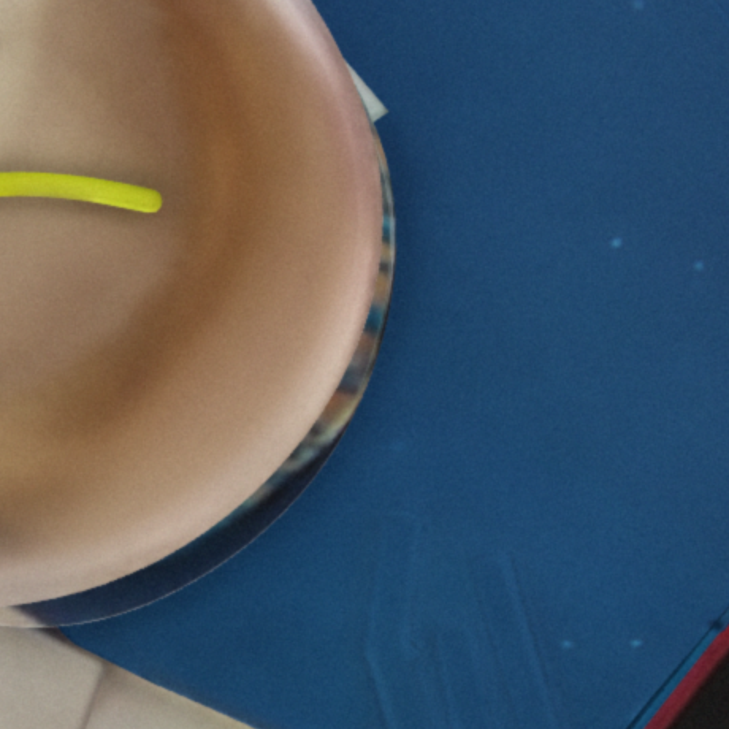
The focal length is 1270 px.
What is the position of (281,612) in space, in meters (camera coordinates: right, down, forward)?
(-0.026, 0.076, 0.390)

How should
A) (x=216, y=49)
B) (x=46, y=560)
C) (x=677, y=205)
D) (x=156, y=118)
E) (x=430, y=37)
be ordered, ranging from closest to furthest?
(x=46, y=560) → (x=216, y=49) → (x=156, y=118) → (x=430, y=37) → (x=677, y=205)

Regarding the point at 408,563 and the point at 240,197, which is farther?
the point at 408,563

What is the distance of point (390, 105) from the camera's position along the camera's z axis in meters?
0.365

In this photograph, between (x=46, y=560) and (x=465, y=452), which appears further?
(x=465, y=452)

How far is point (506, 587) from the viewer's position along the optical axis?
1.322 ft

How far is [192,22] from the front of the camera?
321 mm

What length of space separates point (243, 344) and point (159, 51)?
87 mm

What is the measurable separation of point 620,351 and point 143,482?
0.166 meters

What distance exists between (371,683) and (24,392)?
144 millimetres

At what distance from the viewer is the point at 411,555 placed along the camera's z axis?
1.295 ft

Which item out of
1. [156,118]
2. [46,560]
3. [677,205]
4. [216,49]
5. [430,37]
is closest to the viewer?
[46,560]

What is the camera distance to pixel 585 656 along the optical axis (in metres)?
0.412

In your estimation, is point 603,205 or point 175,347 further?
point 603,205

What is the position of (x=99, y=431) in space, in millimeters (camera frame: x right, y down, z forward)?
(-70, 18, 330)

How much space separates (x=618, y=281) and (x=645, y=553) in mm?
88

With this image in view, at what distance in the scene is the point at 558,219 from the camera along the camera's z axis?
1.254ft

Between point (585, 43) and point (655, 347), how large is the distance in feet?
0.312

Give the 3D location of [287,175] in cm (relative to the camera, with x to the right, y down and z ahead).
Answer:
(-1.9, -4.6, 30.3)

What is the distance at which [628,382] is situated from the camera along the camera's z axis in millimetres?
396

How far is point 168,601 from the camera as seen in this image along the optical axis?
381 mm

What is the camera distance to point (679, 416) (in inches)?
15.79

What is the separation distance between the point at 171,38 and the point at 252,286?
7.2 cm
